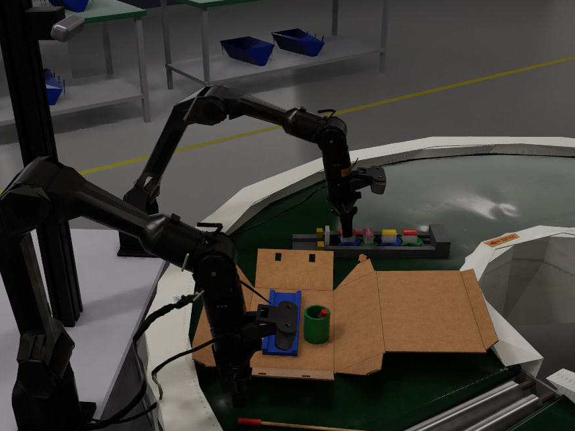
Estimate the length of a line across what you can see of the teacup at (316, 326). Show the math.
Actual size ≈ 7.1 cm
Endpoints: (316, 304), (316, 344)
Apparent size = 344 − 304 = 40 px
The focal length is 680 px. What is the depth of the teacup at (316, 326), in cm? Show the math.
Depth = focal length × actual size / apparent size = 680 × 7.1 / 40 = 120.7 cm
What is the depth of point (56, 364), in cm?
98.9
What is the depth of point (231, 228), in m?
1.580
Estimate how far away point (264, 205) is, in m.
1.709
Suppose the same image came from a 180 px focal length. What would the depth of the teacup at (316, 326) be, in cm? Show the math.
Depth = focal length × actual size / apparent size = 180 × 7.1 / 40 = 31.9 cm
